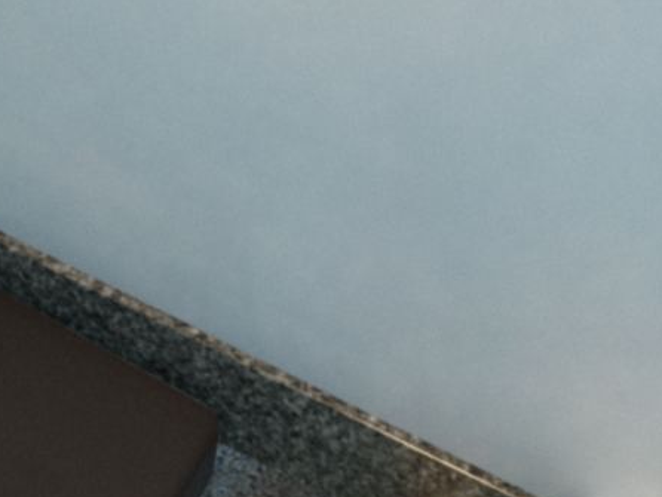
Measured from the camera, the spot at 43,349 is 115.1 centimetres away.
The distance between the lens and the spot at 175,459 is 109.0 centimetres.
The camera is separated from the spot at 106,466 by 107.4 centimetres.
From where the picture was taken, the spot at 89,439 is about 109.1 centimetres away.
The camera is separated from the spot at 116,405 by 112.0 centimetres.
